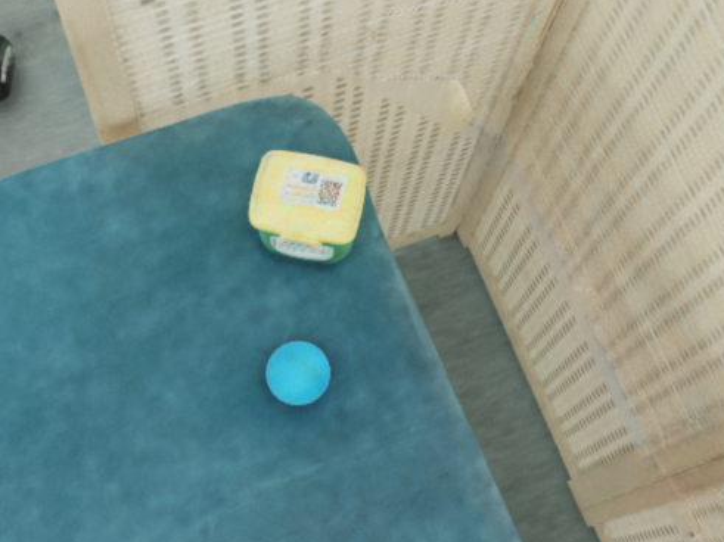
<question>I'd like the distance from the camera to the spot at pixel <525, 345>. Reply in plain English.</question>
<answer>The spot at pixel <525, 345> lies at roughly 1533 millimeters from the camera.</answer>
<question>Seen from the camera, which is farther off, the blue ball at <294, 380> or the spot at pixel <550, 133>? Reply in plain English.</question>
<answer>Of the blue ball at <294, 380> and the spot at pixel <550, 133>, the one farther from the camera is the spot at pixel <550, 133>.</answer>
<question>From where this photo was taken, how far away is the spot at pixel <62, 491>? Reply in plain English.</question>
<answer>The camera sees the spot at pixel <62, 491> at a depth of 784 millimeters.</answer>
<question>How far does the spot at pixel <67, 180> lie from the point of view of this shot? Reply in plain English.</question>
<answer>As far as I can tell, the spot at pixel <67, 180> is 869 millimeters from the camera.</answer>
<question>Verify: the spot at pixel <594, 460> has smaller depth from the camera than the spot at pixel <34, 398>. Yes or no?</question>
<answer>no</answer>
